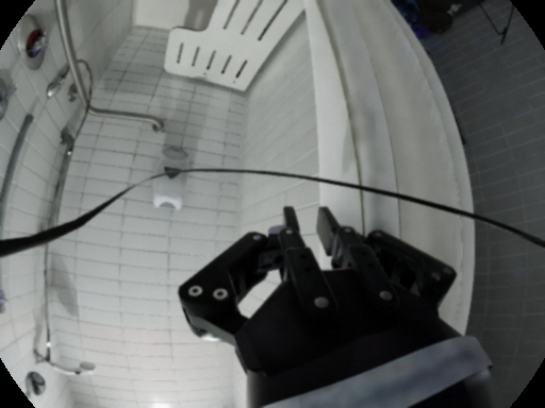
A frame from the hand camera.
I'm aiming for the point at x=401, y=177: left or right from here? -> Right.
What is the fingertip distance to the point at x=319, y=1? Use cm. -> 32.6 centimeters.
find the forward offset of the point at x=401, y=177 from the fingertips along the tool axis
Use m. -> 0.060 meters.
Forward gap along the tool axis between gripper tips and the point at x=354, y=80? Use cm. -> 4.1 centimeters.
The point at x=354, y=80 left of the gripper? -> No.
